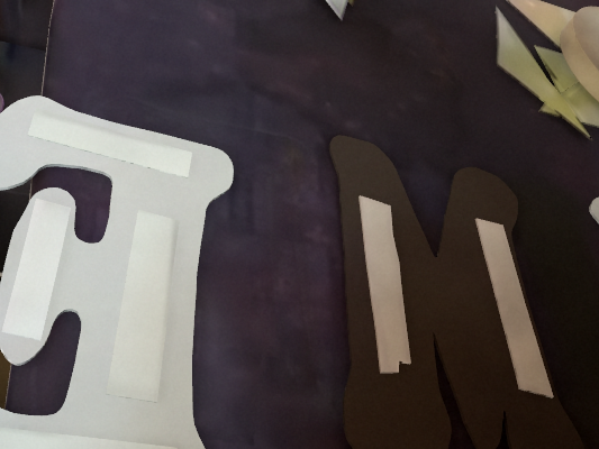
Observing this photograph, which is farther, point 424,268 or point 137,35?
point 137,35

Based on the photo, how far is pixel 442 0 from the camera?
0.541 meters

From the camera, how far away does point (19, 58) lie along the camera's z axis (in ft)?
3.527

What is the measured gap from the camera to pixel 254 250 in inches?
12.94

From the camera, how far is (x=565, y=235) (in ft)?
1.381

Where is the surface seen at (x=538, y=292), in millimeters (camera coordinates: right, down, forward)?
(131, 37, 382)

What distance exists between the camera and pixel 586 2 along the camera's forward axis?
639 mm

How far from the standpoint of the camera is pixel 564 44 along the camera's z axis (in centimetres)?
55.0

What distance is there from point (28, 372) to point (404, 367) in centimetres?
15.7

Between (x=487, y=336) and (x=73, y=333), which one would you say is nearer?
(x=73, y=333)

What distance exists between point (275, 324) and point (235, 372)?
1.21 inches

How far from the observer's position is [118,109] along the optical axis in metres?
0.352

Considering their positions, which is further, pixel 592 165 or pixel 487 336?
pixel 592 165

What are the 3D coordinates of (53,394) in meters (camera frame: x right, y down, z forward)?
(-0.089, 0.062, 0.256)

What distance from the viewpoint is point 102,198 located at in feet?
1.037

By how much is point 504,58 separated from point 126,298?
1.163 ft

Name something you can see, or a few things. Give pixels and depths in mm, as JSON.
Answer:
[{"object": "pale yellow-green paper cutout", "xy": [522, 64], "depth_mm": 520}, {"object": "pastel paper sheet", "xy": [581, 98], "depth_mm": 524}]

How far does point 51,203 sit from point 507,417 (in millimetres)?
224
